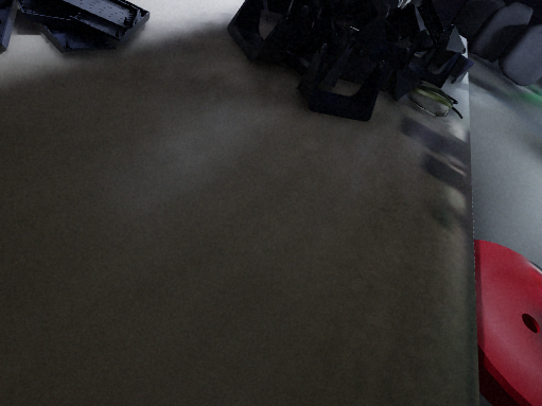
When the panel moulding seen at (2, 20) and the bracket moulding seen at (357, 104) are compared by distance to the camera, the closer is the panel moulding.
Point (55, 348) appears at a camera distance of 233 mm.
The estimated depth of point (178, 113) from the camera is 449 mm.
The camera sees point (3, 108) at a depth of 358 mm.
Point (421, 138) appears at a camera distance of 658 mm.
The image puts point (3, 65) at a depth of 401 mm.
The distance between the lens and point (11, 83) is 386 mm.
